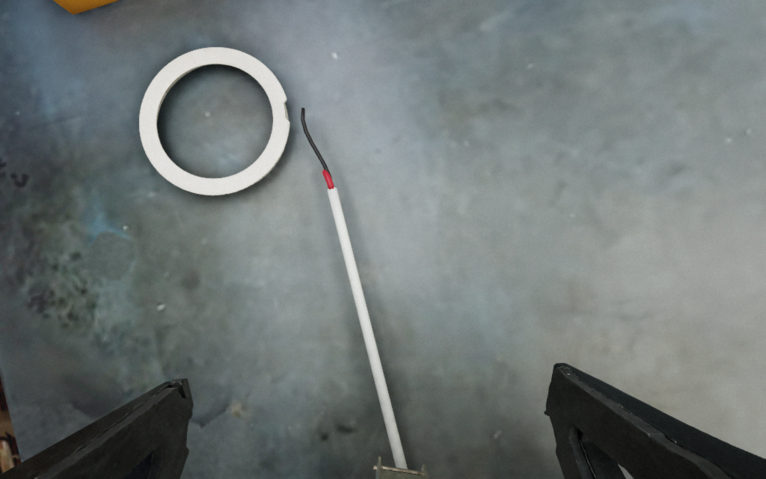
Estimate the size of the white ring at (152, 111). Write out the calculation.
Physical size ≈ 8.5 cm
Edges: (139, 121), (289, 121)
Size in the image = 289 - 139 = 150 px
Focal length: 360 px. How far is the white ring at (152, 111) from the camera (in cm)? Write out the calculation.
Distance from the camera = focal length · physical size / size in the image = 360 · 8.5 / 150 = 20.4 cm
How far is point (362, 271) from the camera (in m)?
0.21
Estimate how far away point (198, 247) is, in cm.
20.9
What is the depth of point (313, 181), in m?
0.21
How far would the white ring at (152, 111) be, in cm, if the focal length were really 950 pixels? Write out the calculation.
Distance from the camera = focal length · physical size / size in the image = 950 · 8.5 / 150 = 53.8 cm
